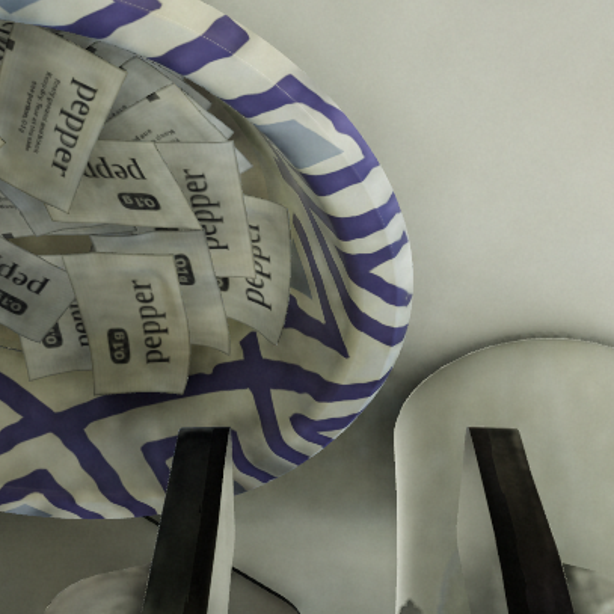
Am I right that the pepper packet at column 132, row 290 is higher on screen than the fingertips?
yes
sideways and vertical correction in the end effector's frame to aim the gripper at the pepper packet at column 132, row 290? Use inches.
1.8 left / 0.6 down
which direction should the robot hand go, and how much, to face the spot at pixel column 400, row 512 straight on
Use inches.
0.7 right / 2.9 down
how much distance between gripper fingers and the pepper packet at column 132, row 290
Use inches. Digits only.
3.9
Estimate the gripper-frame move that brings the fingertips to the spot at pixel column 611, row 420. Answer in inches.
2.6 right / 1.7 down / 2.8 forward
